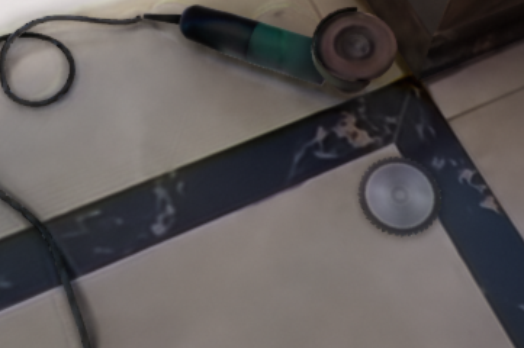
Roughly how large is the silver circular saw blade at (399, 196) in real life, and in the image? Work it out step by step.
Actual size ≈ 10.5 cm
Endpoints: (381, 160), (417, 232)
Apparent size = √((417 - 381)² + (232 - 160)²) = 80 px
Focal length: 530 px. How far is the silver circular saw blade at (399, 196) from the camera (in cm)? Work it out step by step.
Depth = focal length · actual size / apparent size = 530 · 10.5 / 80 = 69.6 cm
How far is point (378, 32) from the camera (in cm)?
68.8
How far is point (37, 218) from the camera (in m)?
0.66
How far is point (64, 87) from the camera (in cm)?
74.0
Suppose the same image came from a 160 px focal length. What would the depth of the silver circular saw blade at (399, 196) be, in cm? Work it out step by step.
Depth = focal length · actual size / apparent size = 160 · 10.5 / 80 = 21.0 cm
